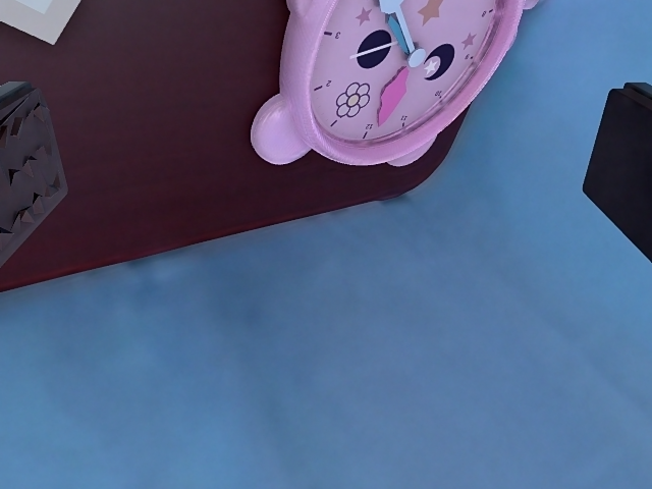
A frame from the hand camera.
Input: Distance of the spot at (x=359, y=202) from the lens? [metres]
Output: 0.45 meters
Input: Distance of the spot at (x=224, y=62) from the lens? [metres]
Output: 0.29 meters
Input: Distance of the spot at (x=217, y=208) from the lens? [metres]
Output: 0.37 meters
